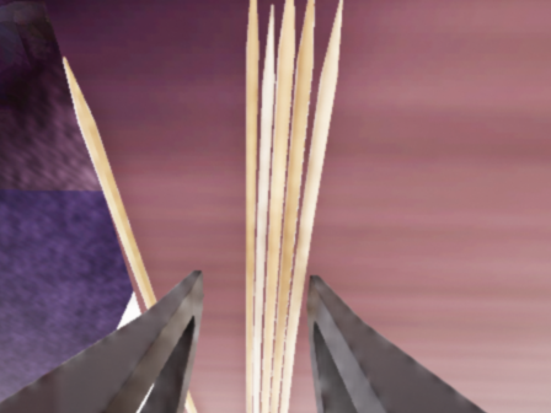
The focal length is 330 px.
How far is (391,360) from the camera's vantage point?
66 mm

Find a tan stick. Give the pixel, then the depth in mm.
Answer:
(149, 295), 118 mm

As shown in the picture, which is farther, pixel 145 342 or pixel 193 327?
pixel 193 327

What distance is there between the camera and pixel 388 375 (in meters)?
0.062

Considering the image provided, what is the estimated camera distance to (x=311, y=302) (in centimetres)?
11.0

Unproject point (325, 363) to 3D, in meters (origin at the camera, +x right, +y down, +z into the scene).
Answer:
(0.014, 0.045, 0.100)

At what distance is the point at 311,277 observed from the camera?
111mm

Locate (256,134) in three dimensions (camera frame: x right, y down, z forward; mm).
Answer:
(-5, -19, 84)

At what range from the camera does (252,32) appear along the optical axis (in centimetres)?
6.9

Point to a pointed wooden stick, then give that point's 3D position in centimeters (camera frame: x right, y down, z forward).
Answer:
(282, 133), at (0.1, -1.9, 8.1)

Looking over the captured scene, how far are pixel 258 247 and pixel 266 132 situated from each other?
4.0 cm

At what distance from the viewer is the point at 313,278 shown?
0.110 m

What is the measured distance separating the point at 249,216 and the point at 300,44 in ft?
0.163

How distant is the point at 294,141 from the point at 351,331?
4.6 cm

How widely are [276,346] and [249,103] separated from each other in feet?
0.326

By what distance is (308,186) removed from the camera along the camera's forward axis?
3.60 inches

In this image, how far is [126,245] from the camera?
10.4cm

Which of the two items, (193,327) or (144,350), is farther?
(193,327)

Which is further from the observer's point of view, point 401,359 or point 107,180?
point 107,180

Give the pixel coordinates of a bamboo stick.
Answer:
(315, 154)
